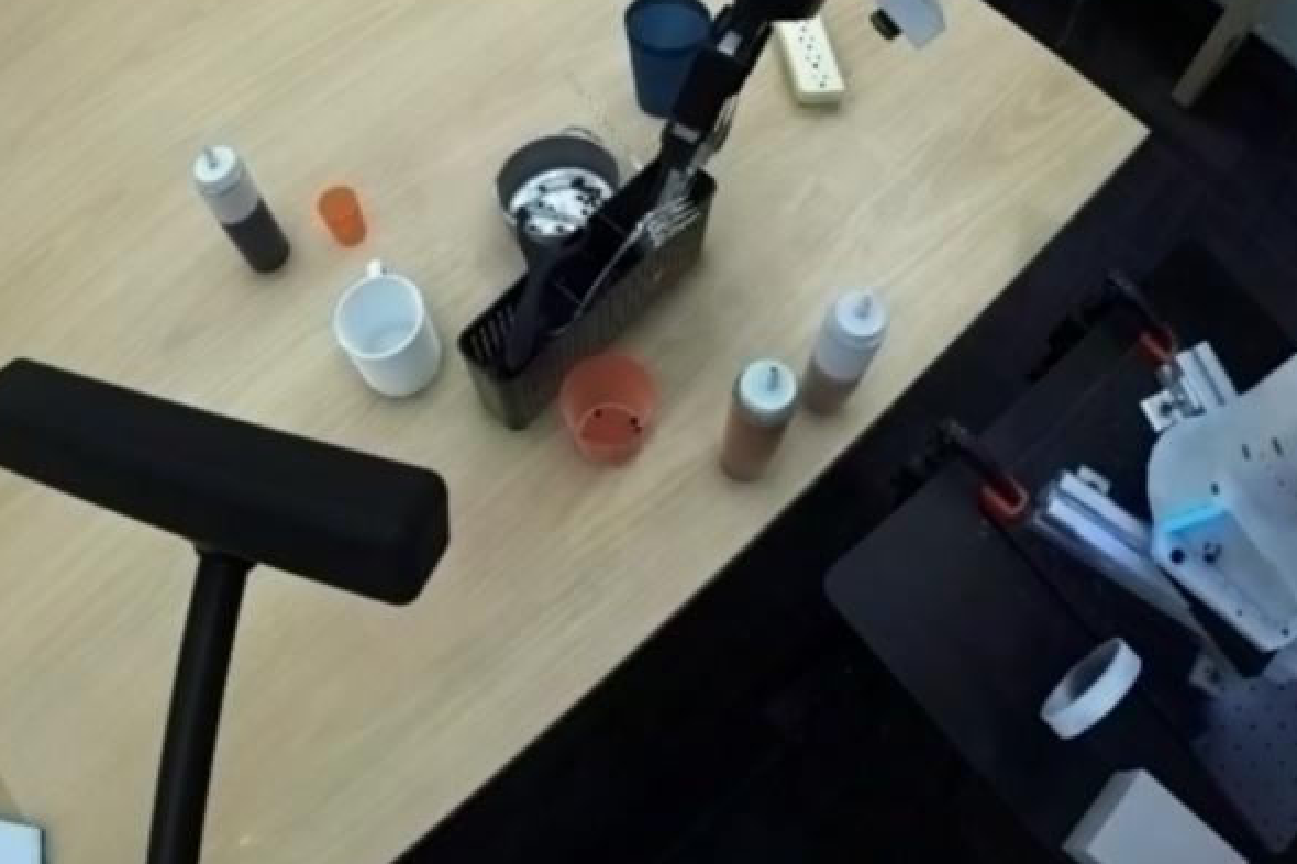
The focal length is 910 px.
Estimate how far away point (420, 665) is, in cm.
69.0
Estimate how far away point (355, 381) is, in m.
0.787
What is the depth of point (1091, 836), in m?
0.611
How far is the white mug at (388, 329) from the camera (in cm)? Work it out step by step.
Physical size ≈ 7.5 cm
Endpoints: (349, 357), (424, 305)
Size in the image = √((424 - 349)² + (357 - 305)²) = 91 px
Distance from the camera = focal length · physical size / size in the image = 910 · 7.5 / 91 = 75.0 cm
